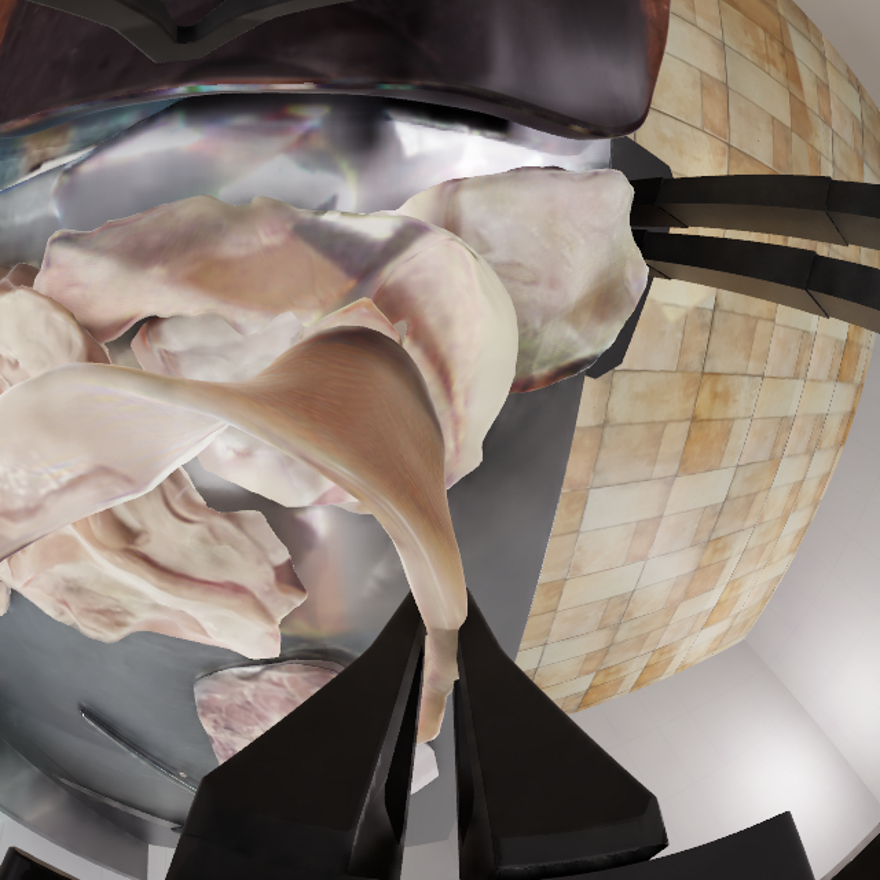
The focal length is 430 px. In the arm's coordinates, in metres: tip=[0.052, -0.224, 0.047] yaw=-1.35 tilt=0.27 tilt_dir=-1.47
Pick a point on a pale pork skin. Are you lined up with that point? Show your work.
Pale pork skin: at (464, 321)
Where the gripper would land: (387, 439)
Offset right in the image ≈ 0.030 m
Offset up in the image ≈ 0.056 m
Image right, in the arm's axes = (cos(yaw), sin(yaw)) = (cos(-1.35), sin(-1.35)) = (0.219, -0.976)
Image up, in the arm's axes = (-sin(yaw), cos(yaw)) = (0.976, 0.219)
Move = offset right × image right + offset up × image up = 0.030 × (0.219, -0.976) + 0.056 × (0.976, 0.219) = (0.061, -0.017) m
Goal = tip + move = (0.052, -0.224) + (0.061, -0.017) = (0.113, -0.241) m
Distance to move = √(0.061² + (-0.017)²) = 0.063 m
Lined up (within 0.02 m)? 0.063 ≥ 0.02, so no
